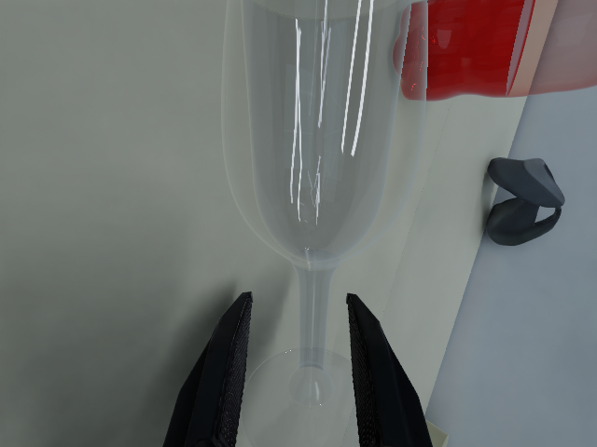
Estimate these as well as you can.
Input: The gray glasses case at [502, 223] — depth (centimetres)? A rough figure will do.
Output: Roughly 50 centimetres
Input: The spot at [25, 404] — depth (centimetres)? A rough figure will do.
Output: Roughly 9 centimetres
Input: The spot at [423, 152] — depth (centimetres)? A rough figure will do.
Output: Roughly 26 centimetres
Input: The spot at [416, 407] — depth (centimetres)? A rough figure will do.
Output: Roughly 8 centimetres
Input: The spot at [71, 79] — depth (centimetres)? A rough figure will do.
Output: Roughly 8 centimetres
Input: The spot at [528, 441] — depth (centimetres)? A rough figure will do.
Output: Roughly 49 centimetres
